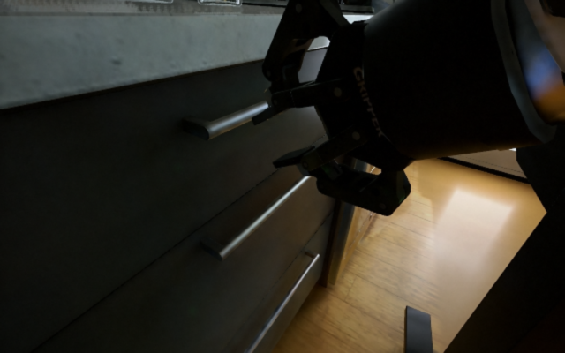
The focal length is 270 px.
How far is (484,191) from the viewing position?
1650 millimetres

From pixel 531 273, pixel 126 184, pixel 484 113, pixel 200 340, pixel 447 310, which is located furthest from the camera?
pixel 447 310

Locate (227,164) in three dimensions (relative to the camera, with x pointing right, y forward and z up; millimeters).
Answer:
(-62, 305, 13)

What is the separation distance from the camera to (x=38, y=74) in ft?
0.428

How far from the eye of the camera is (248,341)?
1.900 feet

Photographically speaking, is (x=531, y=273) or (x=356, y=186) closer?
(x=356, y=186)

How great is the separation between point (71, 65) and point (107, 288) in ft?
0.579

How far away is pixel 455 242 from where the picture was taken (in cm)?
127.3

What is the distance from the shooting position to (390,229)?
1.319 metres

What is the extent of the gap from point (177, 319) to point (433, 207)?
1497mm

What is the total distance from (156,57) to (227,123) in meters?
0.074

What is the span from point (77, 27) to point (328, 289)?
105.5 cm

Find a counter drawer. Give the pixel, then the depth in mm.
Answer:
[267, 317], 631 mm

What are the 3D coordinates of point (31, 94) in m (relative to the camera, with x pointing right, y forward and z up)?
(-0.121, 0.131, 0.039)

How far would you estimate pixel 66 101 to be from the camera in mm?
158

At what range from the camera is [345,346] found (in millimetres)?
855

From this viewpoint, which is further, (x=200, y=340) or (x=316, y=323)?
(x=316, y=323)

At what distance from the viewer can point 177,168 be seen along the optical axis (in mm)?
245
